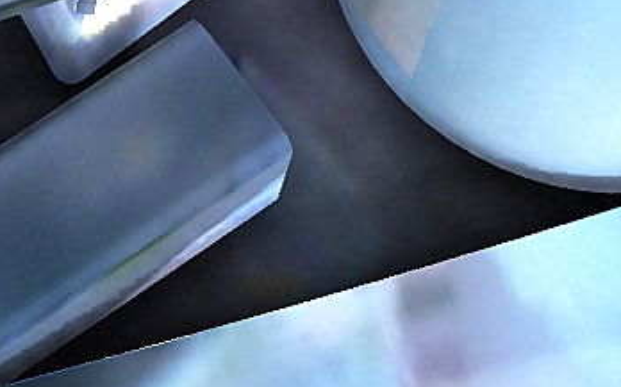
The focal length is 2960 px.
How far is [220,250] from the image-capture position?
323 millimetres

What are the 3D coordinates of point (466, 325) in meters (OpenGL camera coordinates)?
(0.016, -0.014, -0.310)

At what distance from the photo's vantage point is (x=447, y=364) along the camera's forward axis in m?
0.309

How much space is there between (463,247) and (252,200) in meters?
0.026

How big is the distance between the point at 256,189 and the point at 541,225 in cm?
3.6

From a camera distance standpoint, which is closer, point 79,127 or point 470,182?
point 79,127

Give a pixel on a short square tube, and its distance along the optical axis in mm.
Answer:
[161,116], 305 mm

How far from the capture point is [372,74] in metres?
0.332

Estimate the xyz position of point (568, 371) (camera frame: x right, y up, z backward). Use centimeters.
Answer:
(2.7, -1.9, -31.2)

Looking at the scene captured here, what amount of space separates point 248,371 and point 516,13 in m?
0.048

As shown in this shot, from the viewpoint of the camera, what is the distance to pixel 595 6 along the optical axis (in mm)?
277

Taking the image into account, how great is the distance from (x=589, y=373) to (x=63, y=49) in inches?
2.60

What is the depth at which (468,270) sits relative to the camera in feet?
1.017

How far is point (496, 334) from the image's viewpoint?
1.017ft

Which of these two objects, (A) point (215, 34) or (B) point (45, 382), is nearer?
(B) point (45, 382)

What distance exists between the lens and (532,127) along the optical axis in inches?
12.18

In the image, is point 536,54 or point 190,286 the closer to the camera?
point 536,54

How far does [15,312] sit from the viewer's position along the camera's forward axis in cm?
29.7
